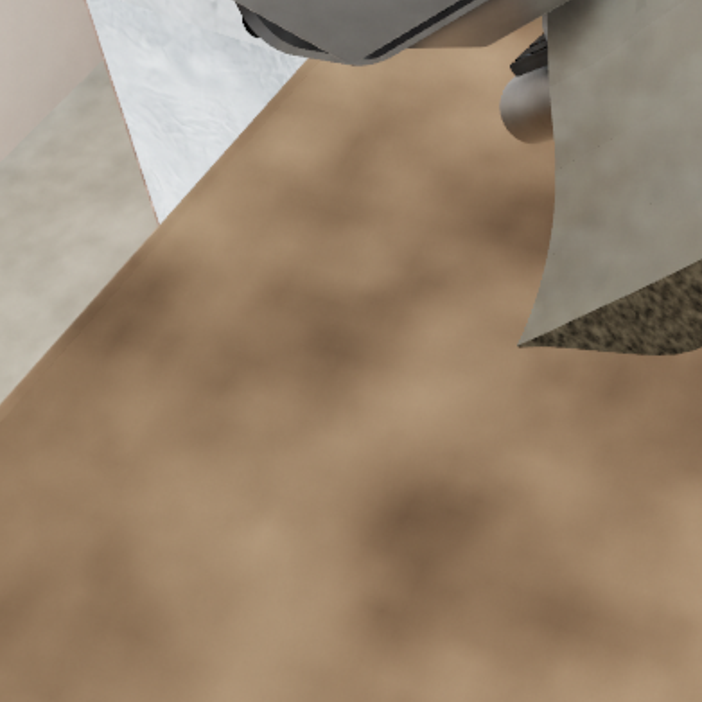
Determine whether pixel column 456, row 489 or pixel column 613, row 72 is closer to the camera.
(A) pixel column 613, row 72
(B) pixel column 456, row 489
(A)
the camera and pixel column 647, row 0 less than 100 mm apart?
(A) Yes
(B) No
(B)
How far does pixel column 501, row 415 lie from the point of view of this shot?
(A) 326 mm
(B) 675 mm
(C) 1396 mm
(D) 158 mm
(A)
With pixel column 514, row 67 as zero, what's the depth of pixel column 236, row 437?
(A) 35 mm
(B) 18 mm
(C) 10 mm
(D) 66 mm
(D)
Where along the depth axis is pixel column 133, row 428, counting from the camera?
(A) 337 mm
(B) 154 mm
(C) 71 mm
(A)
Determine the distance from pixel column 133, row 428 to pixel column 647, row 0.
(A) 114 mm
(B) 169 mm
(B)
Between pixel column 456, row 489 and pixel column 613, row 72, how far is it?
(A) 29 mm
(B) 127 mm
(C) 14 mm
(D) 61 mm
(B)
